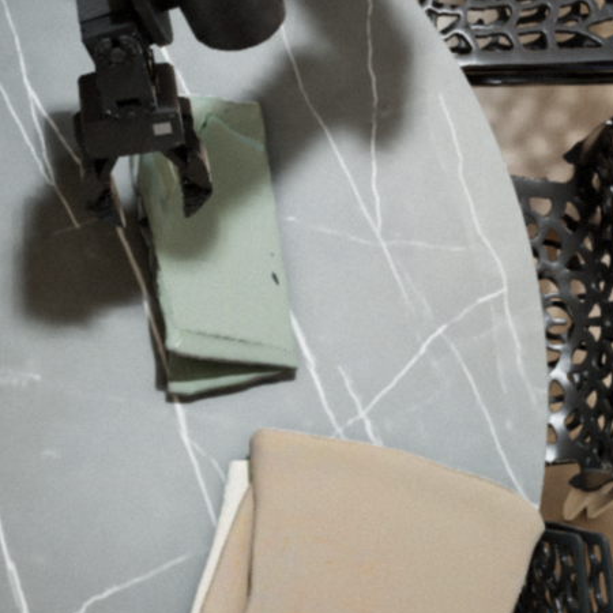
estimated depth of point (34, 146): 1.74 m
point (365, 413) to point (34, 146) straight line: 0.40 m
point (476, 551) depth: 1.68 m
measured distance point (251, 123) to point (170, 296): 0.19 m
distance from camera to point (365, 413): 1.74 m
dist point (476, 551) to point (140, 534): 0.31 m
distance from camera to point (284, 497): 1.67 m
